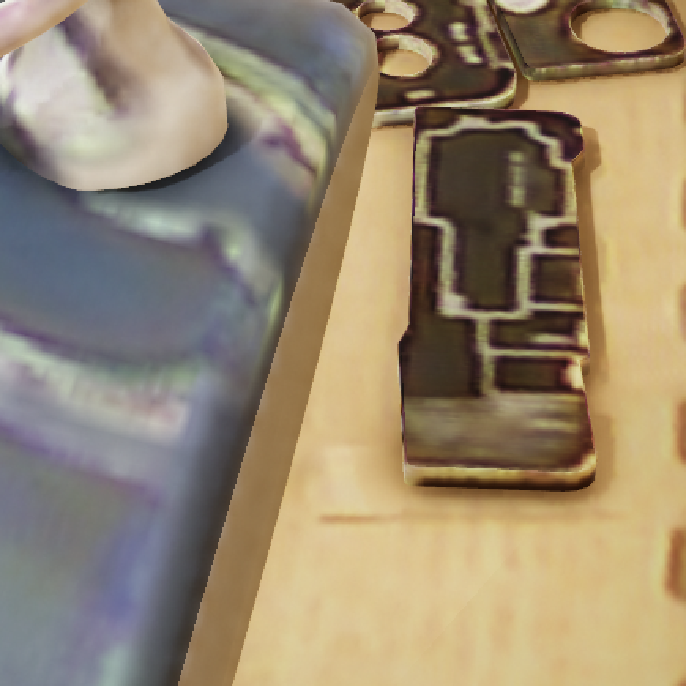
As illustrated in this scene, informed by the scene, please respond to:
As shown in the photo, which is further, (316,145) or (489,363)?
(489,363)

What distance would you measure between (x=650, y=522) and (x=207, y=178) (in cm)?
16.0

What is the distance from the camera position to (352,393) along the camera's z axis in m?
0.391

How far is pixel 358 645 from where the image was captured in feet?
1.176

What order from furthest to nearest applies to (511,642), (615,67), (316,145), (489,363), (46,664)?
(615,67), (489,363), (511,642), (316,145), (46,664)

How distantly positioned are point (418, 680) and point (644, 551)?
0.033m

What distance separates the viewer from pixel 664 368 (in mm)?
396

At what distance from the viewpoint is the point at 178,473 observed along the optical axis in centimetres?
21.2

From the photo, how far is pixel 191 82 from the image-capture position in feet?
0.732

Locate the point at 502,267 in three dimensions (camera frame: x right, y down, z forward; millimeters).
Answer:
(20, -9, 404)

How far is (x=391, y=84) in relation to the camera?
0.435 meters

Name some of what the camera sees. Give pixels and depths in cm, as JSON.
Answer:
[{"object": "small black board strip", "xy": [525, 409], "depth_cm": 38.4}]

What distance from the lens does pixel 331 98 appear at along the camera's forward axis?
0.776 feet

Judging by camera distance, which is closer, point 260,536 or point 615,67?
point 260,536

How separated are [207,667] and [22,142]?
4.3cm

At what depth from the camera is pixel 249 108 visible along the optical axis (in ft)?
0.758

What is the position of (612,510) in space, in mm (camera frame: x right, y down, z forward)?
(31, 19, 376)
